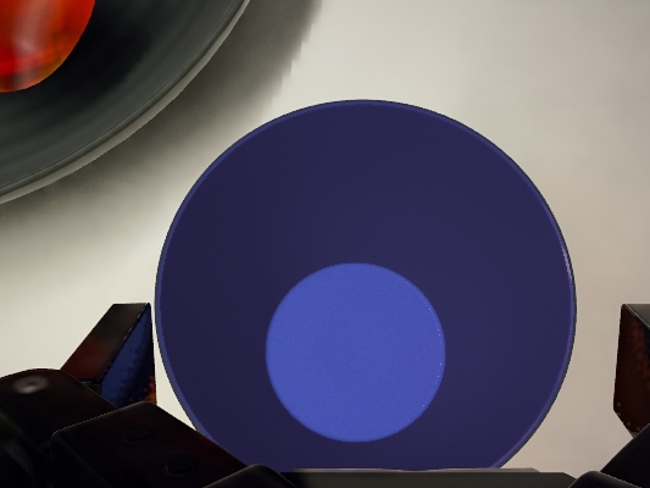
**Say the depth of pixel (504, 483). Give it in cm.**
9.9 centimeters.

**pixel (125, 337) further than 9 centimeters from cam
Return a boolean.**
True

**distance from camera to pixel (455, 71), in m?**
0.281 meters.

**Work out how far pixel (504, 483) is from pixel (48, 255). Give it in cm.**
19.9 centimeters.

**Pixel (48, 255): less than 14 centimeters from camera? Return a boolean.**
False

